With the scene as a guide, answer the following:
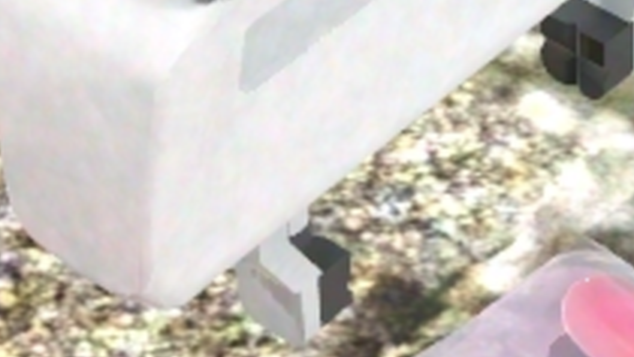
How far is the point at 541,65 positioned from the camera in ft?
2.550

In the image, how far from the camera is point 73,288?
0.734m

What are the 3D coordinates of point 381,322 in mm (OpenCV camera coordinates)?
(13, 29, 722)

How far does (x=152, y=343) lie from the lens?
72.1cm

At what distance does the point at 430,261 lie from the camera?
734 mm

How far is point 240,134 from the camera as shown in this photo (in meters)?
0.626

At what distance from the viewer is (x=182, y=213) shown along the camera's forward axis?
2.027 ft

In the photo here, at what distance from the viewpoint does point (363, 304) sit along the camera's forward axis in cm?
72.6

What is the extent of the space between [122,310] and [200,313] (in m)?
0.016

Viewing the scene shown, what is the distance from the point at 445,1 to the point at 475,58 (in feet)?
0.067

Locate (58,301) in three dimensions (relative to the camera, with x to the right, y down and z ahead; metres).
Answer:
(-0.054, 0.025, 0.731)

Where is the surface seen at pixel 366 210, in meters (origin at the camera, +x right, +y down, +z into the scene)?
(0.011, 0.007, 0.746)

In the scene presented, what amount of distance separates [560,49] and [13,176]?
0.501ft

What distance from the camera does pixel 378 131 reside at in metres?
0.659

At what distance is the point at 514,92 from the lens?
2.530 feet
